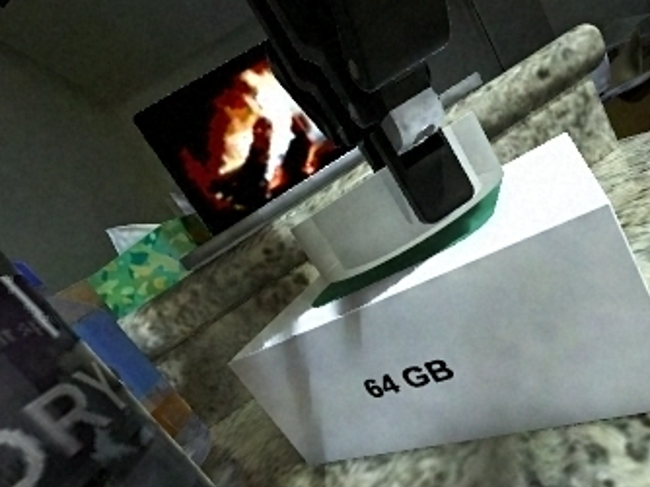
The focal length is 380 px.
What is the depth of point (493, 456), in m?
0.13
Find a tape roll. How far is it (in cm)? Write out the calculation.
Position in the image: (366, 242)
Edge pixels: (380, 169), (425, 239)
Apparent size = √((425 − 380)² + (239 − 169)²) = 83 px
True size ≈ 3.0 cm
Distance = focal length × true size ÷ apparent size = 380 × 3.0 ÷ 83 = 13.7 cm
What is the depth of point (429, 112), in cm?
11.3
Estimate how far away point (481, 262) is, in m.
0.11
